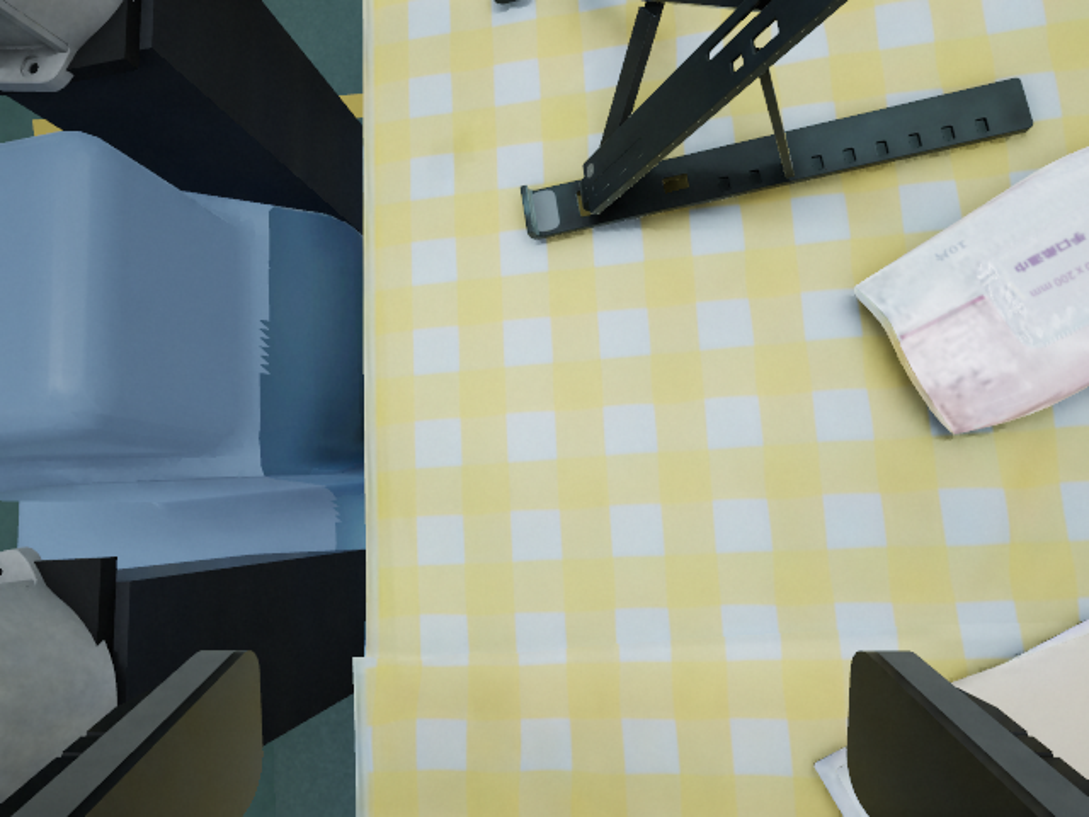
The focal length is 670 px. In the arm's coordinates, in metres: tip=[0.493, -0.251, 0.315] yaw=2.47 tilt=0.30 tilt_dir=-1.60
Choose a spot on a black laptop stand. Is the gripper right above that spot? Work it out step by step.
Black laptop stand: pixel (645, 133)
Spot straight below the gripper: (636, 561)
Gap right in the picture ≈ 0.012 m
Gap up in the picture ≈ 0.204 m
Picture right, in the arm's axes = (cos(yaw), sin(yaw)) = (cos(2.47), sin(2.47)) = (-0.783, 0.622)
Picture up, in the arm's axes = (-sin(yaw), cos(yaw)) = (-0.622, -0.783)
Move = gap right × picture right + gap up × picture up = 0.012 × (-0.783, 0.622) + 0.204 × (-0.622, -0.783) = (-0.136, -0.152) m
New position = tip + move = (0.493, -0.251) + (-0.136, -0.152) = (0.357, -0.403) m
Distance to move = √((-0.136)² + (-0.152)²) = 0.204 m
Lined up (within 0.02 m)? 0.204 ≥ 0.02, so no
